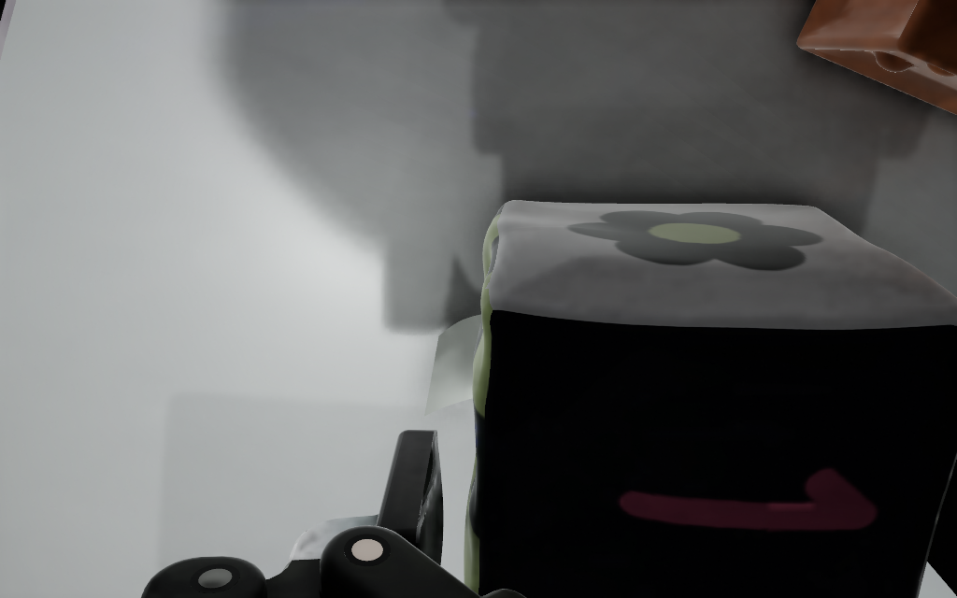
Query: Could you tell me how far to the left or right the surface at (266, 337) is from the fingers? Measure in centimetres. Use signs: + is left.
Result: 8.9
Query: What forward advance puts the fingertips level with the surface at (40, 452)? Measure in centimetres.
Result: 5.1
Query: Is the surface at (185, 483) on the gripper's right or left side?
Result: left
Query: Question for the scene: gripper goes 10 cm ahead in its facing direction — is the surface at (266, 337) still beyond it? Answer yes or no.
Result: no
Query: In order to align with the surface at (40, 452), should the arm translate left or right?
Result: left
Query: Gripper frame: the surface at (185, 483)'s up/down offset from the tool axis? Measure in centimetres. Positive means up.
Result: -3.7
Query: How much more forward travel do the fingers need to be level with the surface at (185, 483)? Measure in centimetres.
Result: 5.1
